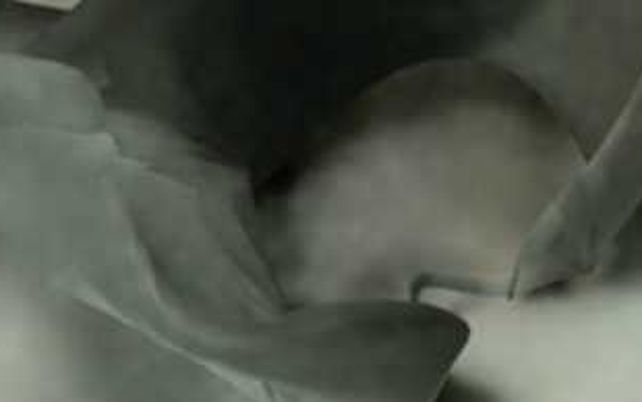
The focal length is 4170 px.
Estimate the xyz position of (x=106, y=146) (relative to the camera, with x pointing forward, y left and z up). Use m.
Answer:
(0.708, 0.036, 0.009)

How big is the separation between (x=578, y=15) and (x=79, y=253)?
145 mm

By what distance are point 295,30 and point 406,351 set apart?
0.121m

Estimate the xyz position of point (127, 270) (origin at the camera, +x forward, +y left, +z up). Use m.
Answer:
(0.713, 0.033, -0.012)

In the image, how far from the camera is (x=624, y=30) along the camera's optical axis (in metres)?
0.819

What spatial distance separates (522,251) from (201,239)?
0.101 metres

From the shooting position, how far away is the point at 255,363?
2.362ft

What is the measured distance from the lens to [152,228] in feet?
2.338

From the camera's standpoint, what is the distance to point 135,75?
74.2cm

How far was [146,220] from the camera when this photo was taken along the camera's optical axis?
71.2cm

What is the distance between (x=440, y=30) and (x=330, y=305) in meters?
0.126

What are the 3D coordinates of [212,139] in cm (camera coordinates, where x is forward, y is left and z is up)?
(72.2, 1.9, 1.1)

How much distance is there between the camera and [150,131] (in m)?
0.706

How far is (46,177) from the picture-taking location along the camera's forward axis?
2.352 ft

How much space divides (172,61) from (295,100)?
6.2 cm

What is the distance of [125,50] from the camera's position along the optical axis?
771 millimetres

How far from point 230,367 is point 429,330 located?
3.8cm

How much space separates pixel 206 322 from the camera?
2.351ft
